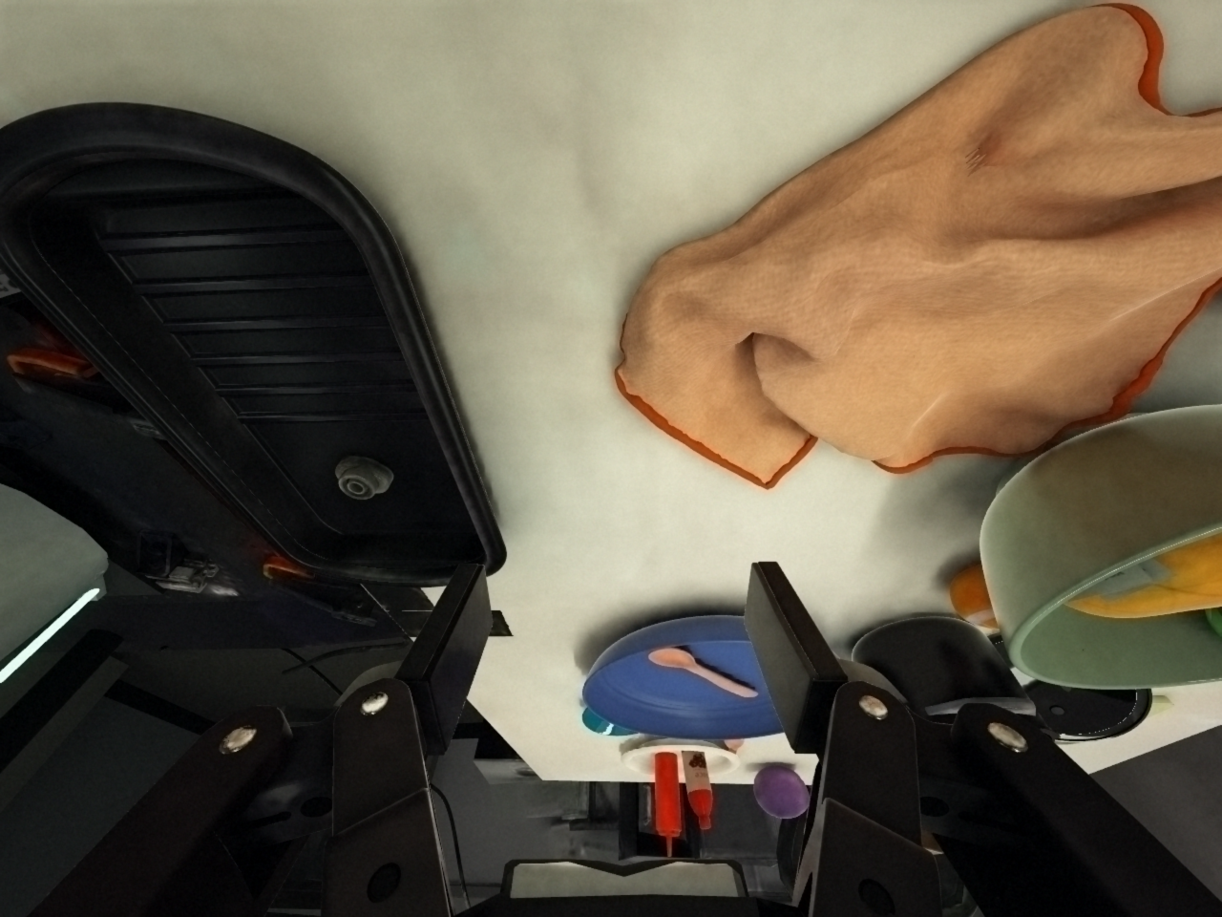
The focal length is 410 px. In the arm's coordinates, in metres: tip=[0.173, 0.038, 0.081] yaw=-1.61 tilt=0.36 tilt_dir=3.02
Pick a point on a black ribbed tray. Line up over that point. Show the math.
Black ribbed tray: pixel (247, 267)
Going straight down, the gripper lands at: (620, 386)
Error right in the image ≈ -0.159 m
Error up in the image ≈ 0.056 m
Image right, in the arm's axes = (cos(yaw), sin(yaw)) = (cos(-1.61), sin(-1.61)) = (-0.039, -0.999)
Image up, in the arm's axes = (-sin(yaw), cos(yaw)) = (0.999, -0.039)
Move = error right * image right + error up * image up = -0.159 * (-0.039, -0.999) + 0.056 * (0.999, -0.039) = (0.062, 0.157) m
New position = tip + move = (0.173, 0.038) + (0.062, 0.157) = (0.235, 0.195) m
Distance to move = sqrt(0.062^2 + 0.157^2) = 0.169 m
Lined up before the move (within 0.02 m)? 0.169 >= 0.02, so no
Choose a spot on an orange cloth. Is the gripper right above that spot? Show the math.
Orange cloth: pixel (1060, 237)
Going straight down, the gripper lands at: (620, 386)
Error right in the image ≈ 0.151 m
Error up in the image ≈ 0.074 m
Image right, in the arm's axes = (cos(yaw), sin(yaw)) = (cos(-1.61), sin(-1.61)) = (-0.039, -0.999)
Image up, in the arm's axes = (-sin(yaw), cos(yaw)) = (0.999, -0.039)
Move = error right * image right + error up * image up = 0.151 * (-0.039, -0.999) + 0.074 * (0.999, -0.039) = (0.068, -0.154) m
New position = tip + move = (0.173, 0.038) + (0.068, -0.154) = (0.241, -0.116) m
Distance to move = sqrt(0.068^2 + (-0.154)^2) = 0.168 m
Lined up (within 0.02 m)? 0.168 >= 0.02, so no
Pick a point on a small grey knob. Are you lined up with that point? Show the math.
Small grey knob: pixel (363, 472)
Going straight down, the gripper lands at: (620, 386)
Error right in the image ≈ -0.146 m
Error up in the image ≈ -0.051 m
Image right, in the arm's axes = (cos(yaw), sin(yaw)) = (cos(-1.61), sin(-1.61)) = (-0.039, -0.999)
Image up, in the arm's axes = (-sin(yaw), cos(yaw)) = (0.999, -0.039)
Move = error right * image right + error up * image up = -0.146 * (-0.039, -0.999) + (-0.051) * (0.999, -0.039) = (-0.045, 0.148) m
New position = tip + move = (0.173, 0.038) + (-0.045, 0.148) = (0.128, 0.186) m
Distance to move = sqrt((-0.045)^2 + 0.148^2) = 0.155 m
Lined up (within 0.02 m)? 0.155 >= 0.02, so no
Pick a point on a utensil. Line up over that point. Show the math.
Utensil: pixel (671, 660)
Going straight down, the gripper lands at: (620, 386)
Error right in the image ≈ 0.055 m
Error up in the image ≈ -0.297 m
Image right, in the arm's axes = (cos(yaw), sin(yaw)) = (cos(-1.61), sin(-1.61)) = (-0.039, -0.999)
Image up, in the arm's axes = (-sin(yaw), cos(yaw)) = (0.999, -0.039)
Move = error right * image right + error up * image up = 0.055 * (-0.039, -0.999) + (-0.297) * (0.999, -0.039) = (-0.299, -0.043) m
New position = tip + move = (0.173, 0.038) + (-0.299, -0.043) = (-0.126, -0.005) m
Distance to move = sqrt((-0.299)^2 + (-0.043)^2) = 0.302 m
Lined up before the move (within 0.02 m)? 0.302 >= 0.02, so no
